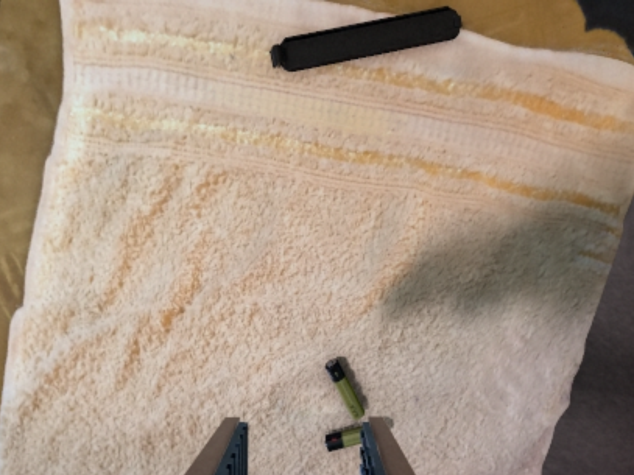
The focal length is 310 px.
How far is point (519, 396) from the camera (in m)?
0.228
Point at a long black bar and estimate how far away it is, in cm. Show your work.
Location: (374, 33)
Opposite edges: (271, 58), (460, 20)
Size in pixels = sqrt((460 - 271)^2 + (58 - 20)^2) = 193 px
Real size ≈ 11.7 cm
Distance from the camera = focal length * real size / size in pixels = 310 * 11.7 / 193 = 18.8 cm
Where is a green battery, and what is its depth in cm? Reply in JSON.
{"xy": [354, 438], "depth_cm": 21.2}
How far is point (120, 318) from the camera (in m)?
0.202
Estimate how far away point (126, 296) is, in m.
0.201
